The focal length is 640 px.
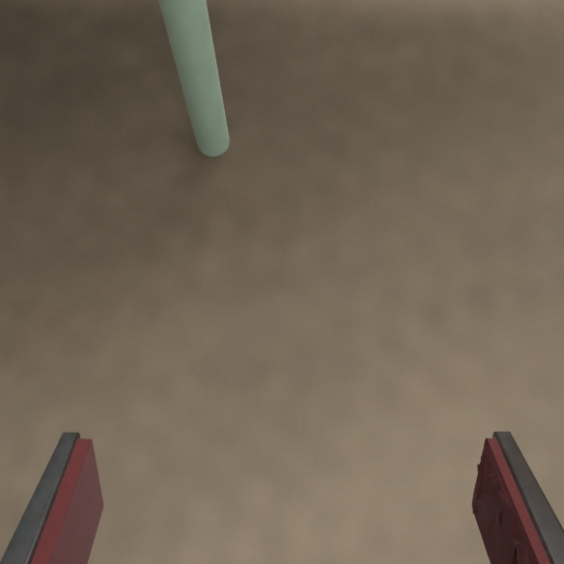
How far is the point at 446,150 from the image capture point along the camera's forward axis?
3.338 ft

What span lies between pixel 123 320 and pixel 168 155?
0.896ft

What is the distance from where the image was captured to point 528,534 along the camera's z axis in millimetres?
118

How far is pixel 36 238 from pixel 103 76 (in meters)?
0.298

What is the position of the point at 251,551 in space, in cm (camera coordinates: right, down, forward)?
(-4.0, 35.3, 84.6)

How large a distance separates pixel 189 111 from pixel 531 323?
57.6 centimetres

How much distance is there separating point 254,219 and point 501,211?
1.237 ft

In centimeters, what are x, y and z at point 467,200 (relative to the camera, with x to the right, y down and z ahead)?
(28.5, -12.5, 99.2)

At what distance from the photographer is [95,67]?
3.509 feet

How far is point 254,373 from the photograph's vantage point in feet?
3.004

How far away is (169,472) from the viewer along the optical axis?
0.876 m

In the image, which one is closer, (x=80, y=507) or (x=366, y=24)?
(x=80, y=507)

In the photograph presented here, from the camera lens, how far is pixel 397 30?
108.5cm

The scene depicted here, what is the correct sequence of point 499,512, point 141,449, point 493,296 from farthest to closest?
point 493,296, point 141,449, point 499,512

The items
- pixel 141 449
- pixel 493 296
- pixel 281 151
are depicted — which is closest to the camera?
pixel 141 449

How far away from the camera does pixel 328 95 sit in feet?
3.442

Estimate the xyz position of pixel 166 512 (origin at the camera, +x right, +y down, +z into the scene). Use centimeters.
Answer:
(-15.4, 30.8, 86.1)

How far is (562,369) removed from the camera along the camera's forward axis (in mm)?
914

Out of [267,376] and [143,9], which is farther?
[143,9]

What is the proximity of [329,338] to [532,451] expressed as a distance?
12.31 inches

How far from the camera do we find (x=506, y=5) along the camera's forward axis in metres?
1.098

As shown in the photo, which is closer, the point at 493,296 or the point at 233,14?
the point at 493,296

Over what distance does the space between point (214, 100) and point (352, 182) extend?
25.3 cm
